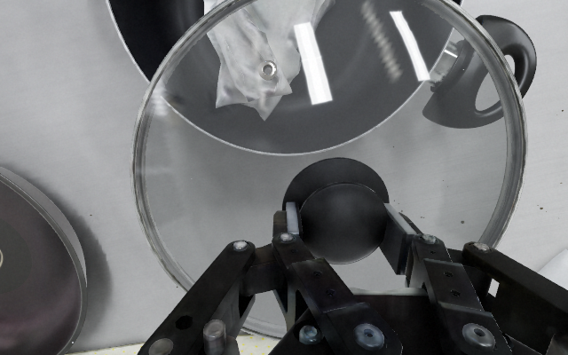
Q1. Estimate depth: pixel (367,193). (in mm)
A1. Around 141 millimeters.

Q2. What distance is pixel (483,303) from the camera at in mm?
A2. Around 115 millimeters.

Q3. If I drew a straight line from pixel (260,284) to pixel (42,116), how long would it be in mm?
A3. Around 345 millimeters.

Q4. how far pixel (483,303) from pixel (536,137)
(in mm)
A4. Around 340 millimeters.

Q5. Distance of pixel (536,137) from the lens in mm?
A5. Around 351 millimeters.

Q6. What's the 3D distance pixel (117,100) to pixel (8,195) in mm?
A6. Around 174 millimeters.

